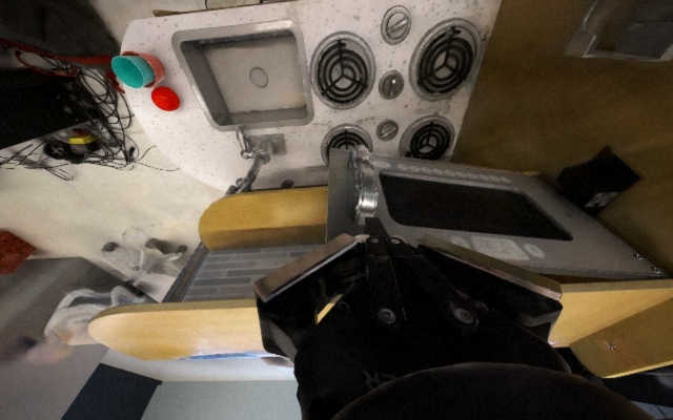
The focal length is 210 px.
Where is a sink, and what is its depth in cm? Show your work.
Pixel: (253, 71)
Edges: (189, 83), (308, 70)
Span in the image = √((308 - 189)² + (83 - 70)²) = 120 px
True span ≈ 25.4 cm
Distance from the camera = focal length × true span / span in the image = 210 × 25.4 / 120 = 44.5 cm
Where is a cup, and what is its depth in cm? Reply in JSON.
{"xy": [159, 74], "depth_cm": 39.8}
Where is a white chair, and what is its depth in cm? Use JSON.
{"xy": [121, 296], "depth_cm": 135.7}
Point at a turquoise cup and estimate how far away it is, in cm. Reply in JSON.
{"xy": [128, 75], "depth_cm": 38.5}
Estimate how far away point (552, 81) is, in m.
0.278
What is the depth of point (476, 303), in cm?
8.0
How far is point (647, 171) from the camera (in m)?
0.197
